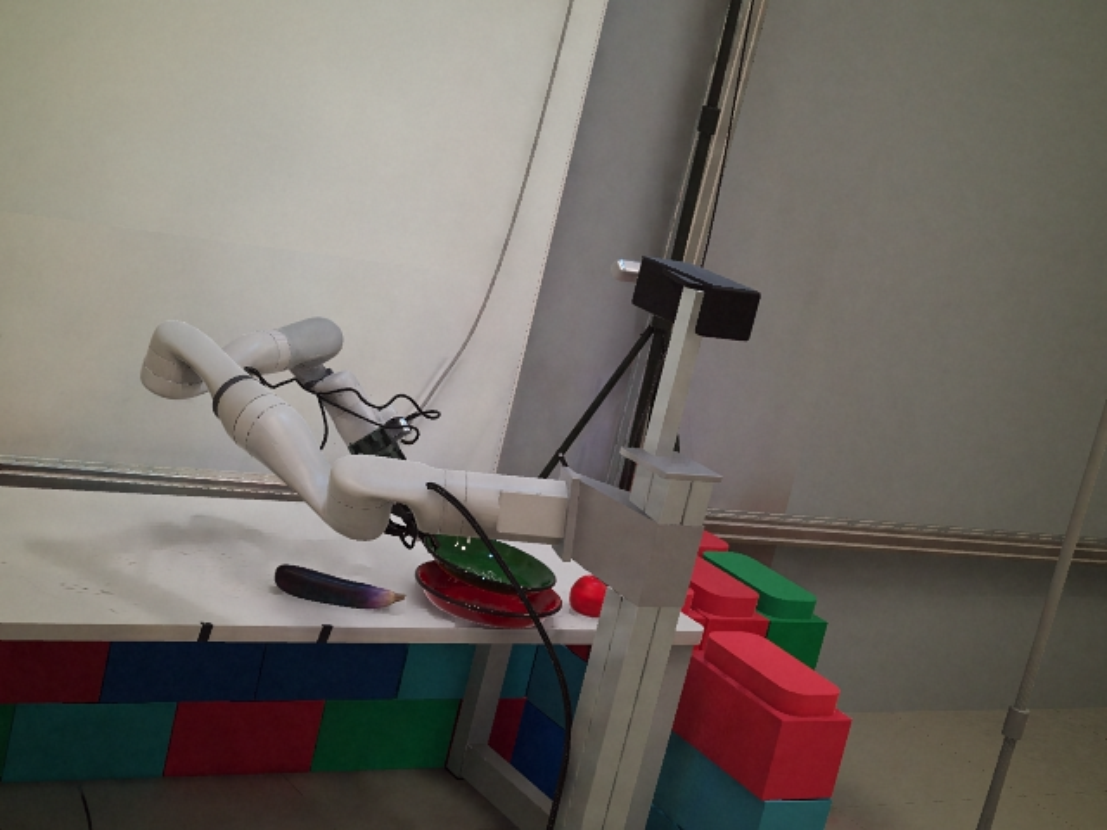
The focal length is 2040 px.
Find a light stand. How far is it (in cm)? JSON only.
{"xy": [637, 431], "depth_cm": 381.5}
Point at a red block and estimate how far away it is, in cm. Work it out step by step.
Pixel: (779, 706)
Endpoints: (728, 773), (802, 663)
Size in pixels = √((802 − 728)² + (773 − 663)²) = 133 px
Physical size ≈ 23.5 cm
Distance from the camera = focal length × physical size ÷ size in pixels = 2040 × 23.5 ÷ 133 = 360.5 cm
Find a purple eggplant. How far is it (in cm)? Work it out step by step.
Pixel: (369, 599)
Endpoints: (275, 576), (391, 605)
Size in pixels = √((391 − 275)² + (605 − 576)²) = 120 px
Physical size ≈ 18.8 cm
Distance from the camera = focal length × physical size ÷ size in pixels = 2040 × 18.8 ÷ 120 = 319.6 cm
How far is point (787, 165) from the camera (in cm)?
435.5
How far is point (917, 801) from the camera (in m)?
4.504
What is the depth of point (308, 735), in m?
3.862
